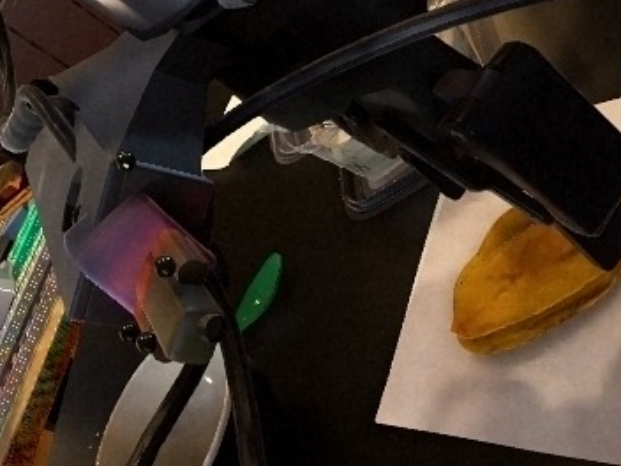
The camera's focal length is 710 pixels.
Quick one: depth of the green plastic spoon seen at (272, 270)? Approximately 47.5 cm.
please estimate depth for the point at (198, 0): The point at (198, 0) sits about 17.5 cm away.
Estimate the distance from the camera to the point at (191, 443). The depth is 42.0 cm.
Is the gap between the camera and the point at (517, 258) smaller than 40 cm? yes
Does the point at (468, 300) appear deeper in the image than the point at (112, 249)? yes
